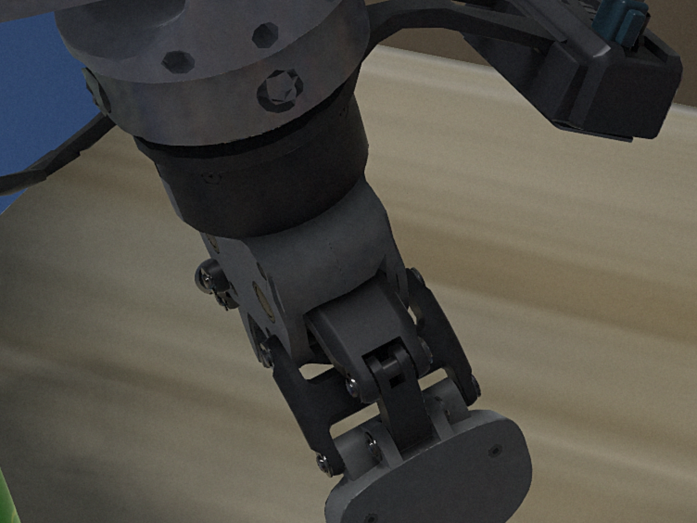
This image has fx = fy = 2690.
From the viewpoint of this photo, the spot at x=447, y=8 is 736 millimeters away.
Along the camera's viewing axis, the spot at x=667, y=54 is 760 millimeters out.
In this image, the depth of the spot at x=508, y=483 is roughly 756 millimeters.
